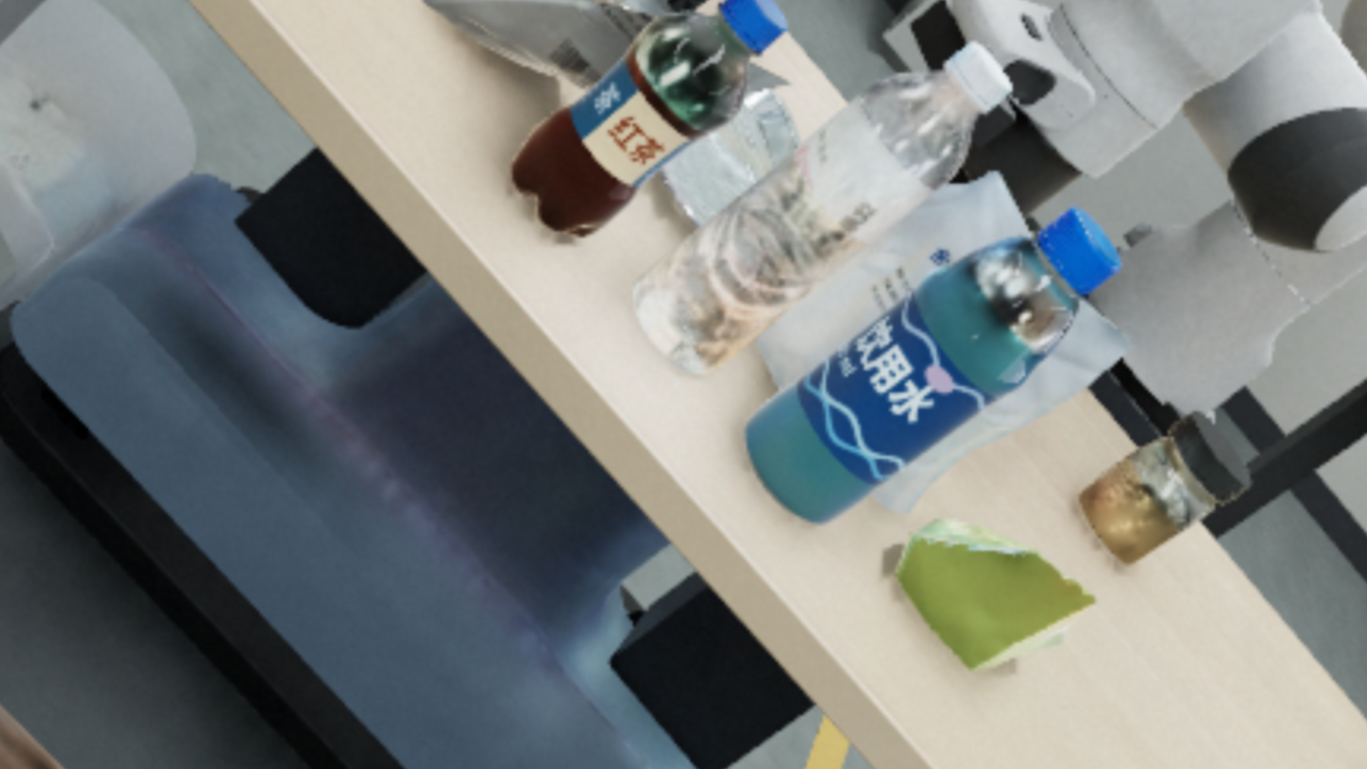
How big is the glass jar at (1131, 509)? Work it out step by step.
True span ≈ 7.7 cm
Endpoints: (1094, 535), (1189, 470)
Span in pixels = sqrt((1189 - 1094)^2 + (535 - 470)^2) = 115 px
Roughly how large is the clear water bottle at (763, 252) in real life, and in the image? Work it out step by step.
True span ≈ 20.0 cm
Endpoints: (652, 344), (964, 89)
Span in pixels = sqrt((964 - 652)^2 + (344 - 89)^2) = 403 px
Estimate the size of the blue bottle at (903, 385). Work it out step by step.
True span ≈ 18.1 cm
Endpoints: (768, 493), (1053, 267)
Span in pixels = sqrt((1053 - 768)^2 + (493 - 267)^2) = 364 px
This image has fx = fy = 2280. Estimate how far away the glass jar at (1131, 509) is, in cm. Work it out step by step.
Depth = focal length * true span / span in pixels = 2280 * 7.7 / 115 = 152.7 cm
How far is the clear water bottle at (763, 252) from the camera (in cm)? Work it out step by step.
Depth = focal length * true span / span in pixels = 2280 * 20.0 / 403 = 113.2 cm
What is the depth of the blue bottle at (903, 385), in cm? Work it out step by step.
Depth = focal length * true span / span in pixels = 2280 * 18.1 / 364 = 113.4 cm
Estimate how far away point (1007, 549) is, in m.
1.172
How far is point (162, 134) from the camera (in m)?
2.123
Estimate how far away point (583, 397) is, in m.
1.061
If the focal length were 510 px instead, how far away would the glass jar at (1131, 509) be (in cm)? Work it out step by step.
Depth = focal length * true span / span in pixels = 510 * 7.7 / 115 = 34.1 cm
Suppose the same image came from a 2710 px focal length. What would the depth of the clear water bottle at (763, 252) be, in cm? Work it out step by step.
Depth = focal length * true span / span in pixels = 2710 * 20.0 / 403 = 134.5 cm
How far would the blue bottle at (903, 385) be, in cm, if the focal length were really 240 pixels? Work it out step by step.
Depth = focal length * true span / span in pixels = 240 * 18.1 / 364 = 11.9 cm
